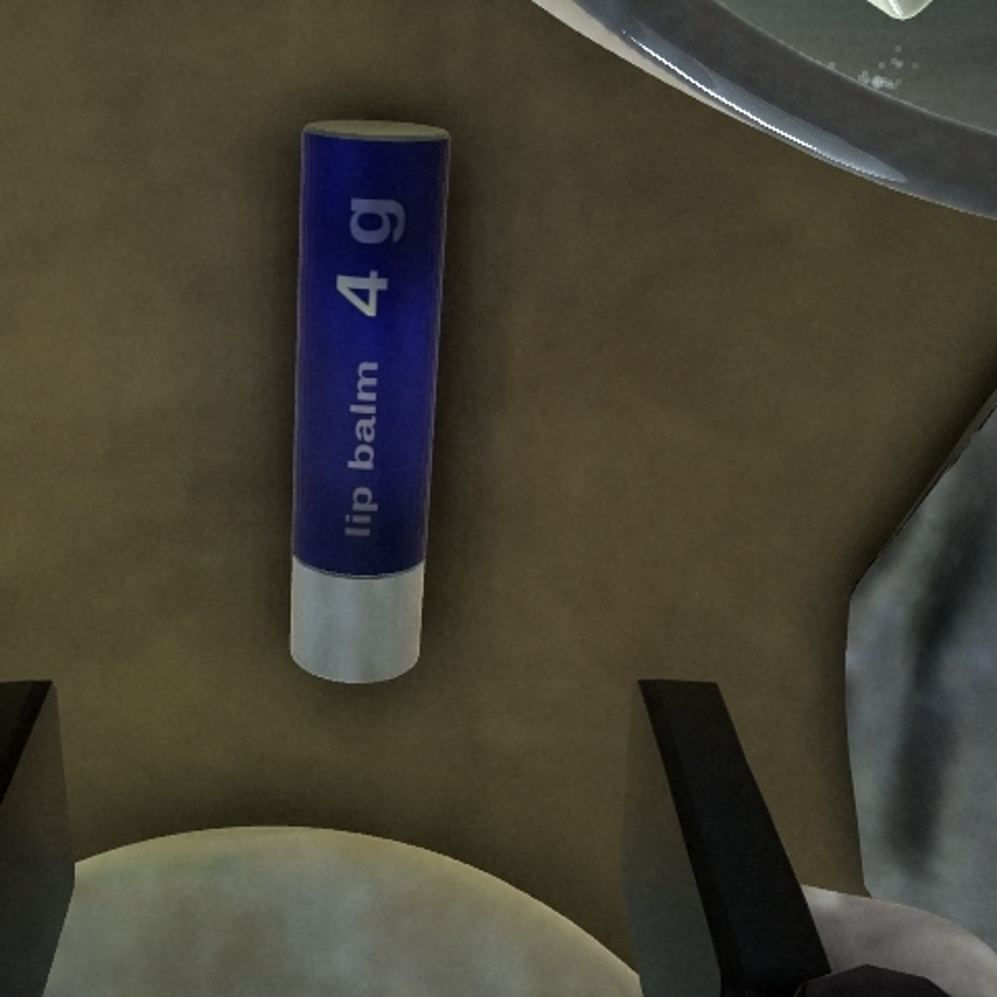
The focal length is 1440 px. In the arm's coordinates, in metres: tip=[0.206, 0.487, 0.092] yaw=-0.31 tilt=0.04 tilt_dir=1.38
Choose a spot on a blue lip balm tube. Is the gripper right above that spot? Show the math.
Blue lip balm tube: at (387, 173)
Going straight down, the gripper lands at: (359, 539)
Gap right in the picture ≈ 0.004 m
Gap up in the picture ≈ 0.043 m
Picture right, in the arm's axes = (cos(yaw), sin(yaw)) = (cos(-0.31), sin(-0.31)) = (0.952, -0.305)
Picture up, in the arm's axes = (-sin(yaw), cos(yaw)) = (0.305, 0.952)
Move = gap right * picture right + gap up * picture up = 0.004 * (0.952, -0.305) + 0.043 * (0.305, 0.952) = (0.017, 0.040) m
New position = tip + move = (0.206, 0.487) + (0.017, 0.040) = (0.223, 0.527) m
Distance to move = sqrt(0.017^2 + 0.040^2) = 0.043 m
Lined up (within 0.02 m)? 0.043 >= 0.02, so no
